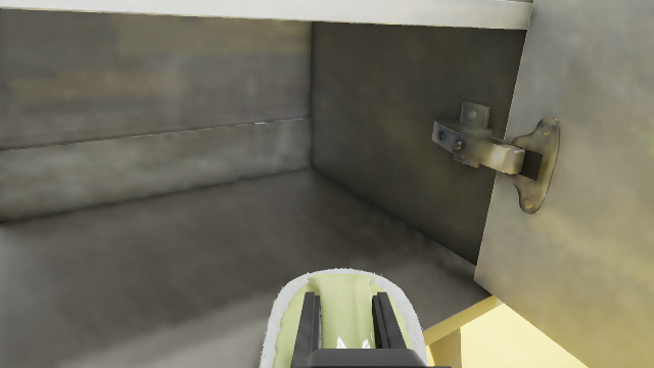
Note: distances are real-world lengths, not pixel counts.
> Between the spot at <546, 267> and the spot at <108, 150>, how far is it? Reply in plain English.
The vector from the spot at <108, 150> to the spot at <546, 267> has a length of 39.3 cm.
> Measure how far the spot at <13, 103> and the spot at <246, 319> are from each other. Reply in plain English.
The estimated distance from the spot at <246, 319> to the spot at <13, 103> is 28.5 cm.
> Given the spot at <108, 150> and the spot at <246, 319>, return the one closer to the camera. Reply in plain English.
Looking at the spot at <108, 150> and the spot at <246, 319>, the camera sits closer to the spot at <246, 319>.
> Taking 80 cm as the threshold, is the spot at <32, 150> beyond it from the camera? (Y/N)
N
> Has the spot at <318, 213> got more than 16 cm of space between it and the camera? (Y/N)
Y
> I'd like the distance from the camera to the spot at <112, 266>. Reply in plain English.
The spot at <112, 266> lies at roughly 30.9 cm from the camera.
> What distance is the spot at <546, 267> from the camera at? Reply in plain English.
The spot at <546, 267> has a depth from the camera of 24.5 cm.
